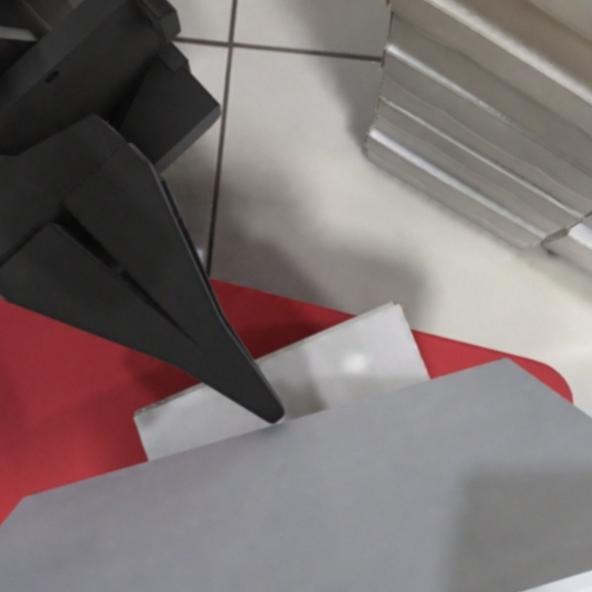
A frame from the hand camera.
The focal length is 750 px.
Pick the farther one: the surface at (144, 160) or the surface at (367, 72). the surface at (367, 72)
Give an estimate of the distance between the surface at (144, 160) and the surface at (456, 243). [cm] 43.1 cm
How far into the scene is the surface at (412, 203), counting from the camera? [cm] 57.8 cm
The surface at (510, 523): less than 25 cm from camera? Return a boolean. true
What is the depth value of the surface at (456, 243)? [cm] 57.4 cm
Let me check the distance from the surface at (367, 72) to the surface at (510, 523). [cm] 51.8 cm
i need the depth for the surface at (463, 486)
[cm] 13.4 cm
